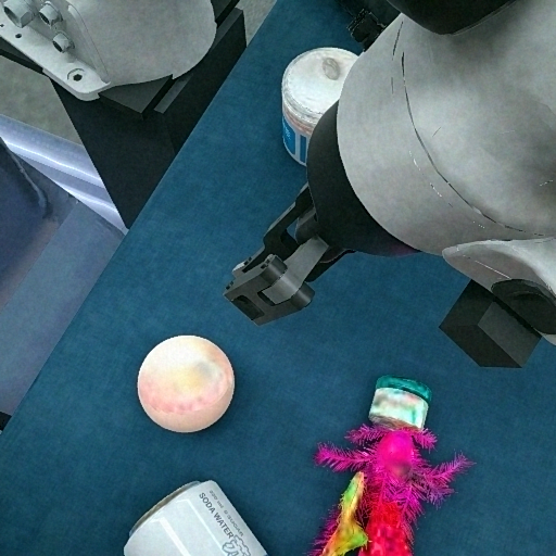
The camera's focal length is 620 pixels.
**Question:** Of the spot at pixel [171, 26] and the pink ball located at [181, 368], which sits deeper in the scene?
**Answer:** That's the spot at pixel [171, 26].

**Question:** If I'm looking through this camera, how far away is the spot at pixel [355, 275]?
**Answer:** The spot at pixel [355, 275] sits about 47.2 centimetres away.

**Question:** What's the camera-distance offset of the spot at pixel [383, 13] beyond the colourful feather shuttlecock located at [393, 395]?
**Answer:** Around 14.8 centimetres deeper.

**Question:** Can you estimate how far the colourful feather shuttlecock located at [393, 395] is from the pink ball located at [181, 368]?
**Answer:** Roughly 13.7 centimetres in a straight line.

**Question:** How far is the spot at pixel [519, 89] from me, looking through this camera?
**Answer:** Depth: 13.6 centimetres.

